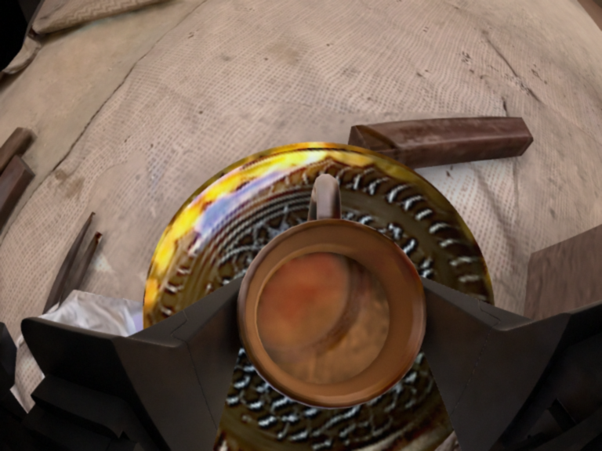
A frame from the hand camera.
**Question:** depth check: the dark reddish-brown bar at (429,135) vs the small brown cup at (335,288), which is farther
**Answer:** the dark reddish-brown bar

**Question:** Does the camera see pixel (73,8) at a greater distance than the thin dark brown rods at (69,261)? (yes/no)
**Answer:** yes

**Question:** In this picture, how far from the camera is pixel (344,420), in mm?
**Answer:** about 129 millimetres

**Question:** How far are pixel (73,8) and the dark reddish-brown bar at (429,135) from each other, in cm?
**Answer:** about 69.3 centimetres

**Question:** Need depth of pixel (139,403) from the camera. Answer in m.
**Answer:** about 0.039 metres

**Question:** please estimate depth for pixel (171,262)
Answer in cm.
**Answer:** about 14.9 centimetres

